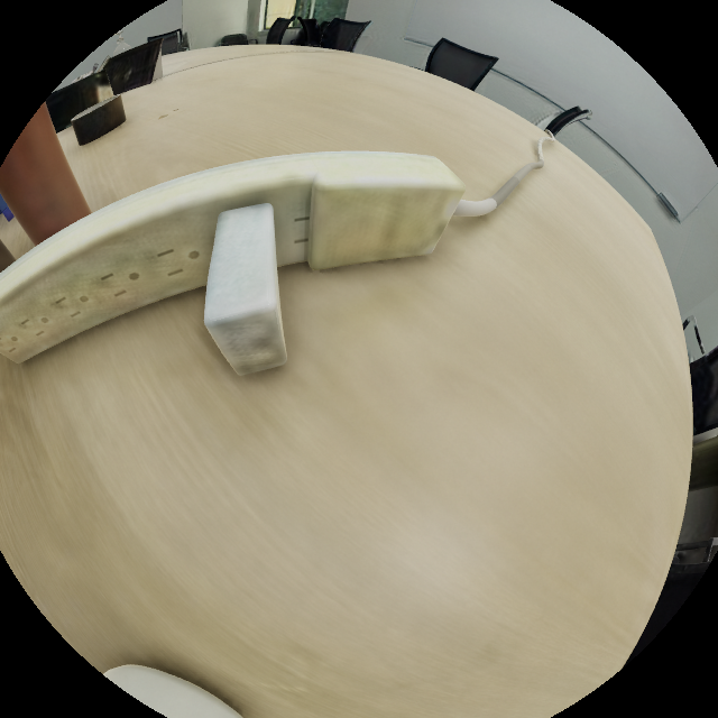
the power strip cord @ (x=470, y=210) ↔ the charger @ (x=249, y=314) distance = 13.9 cm
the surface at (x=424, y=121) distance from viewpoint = 26.8 cm
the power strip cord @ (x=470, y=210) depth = 13.9 cm
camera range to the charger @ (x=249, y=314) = 7.1 cm
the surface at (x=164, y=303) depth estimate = 11.1 cm
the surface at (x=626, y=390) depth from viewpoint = 14.4 cm
